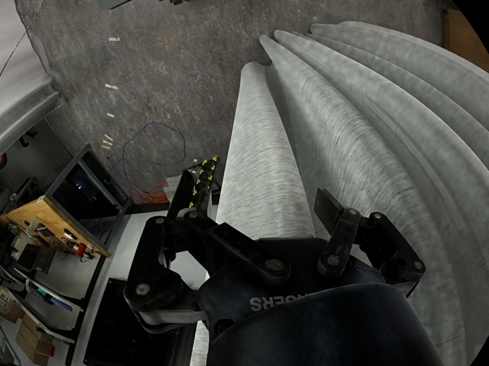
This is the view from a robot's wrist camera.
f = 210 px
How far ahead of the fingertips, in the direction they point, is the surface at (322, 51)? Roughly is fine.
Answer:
25 centimeters
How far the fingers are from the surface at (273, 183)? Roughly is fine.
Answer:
7 centimeters
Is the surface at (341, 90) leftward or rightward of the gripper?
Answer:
Right
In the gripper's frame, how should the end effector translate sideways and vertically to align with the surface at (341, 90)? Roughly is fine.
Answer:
Right: 19 centimeters, up: 11 centimeters
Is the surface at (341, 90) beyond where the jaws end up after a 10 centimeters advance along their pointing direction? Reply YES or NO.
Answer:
YES
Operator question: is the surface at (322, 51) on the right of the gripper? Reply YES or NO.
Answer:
YES
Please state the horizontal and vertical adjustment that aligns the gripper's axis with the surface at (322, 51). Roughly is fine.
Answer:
Right: 16 centimeters, up: 19 centimeters
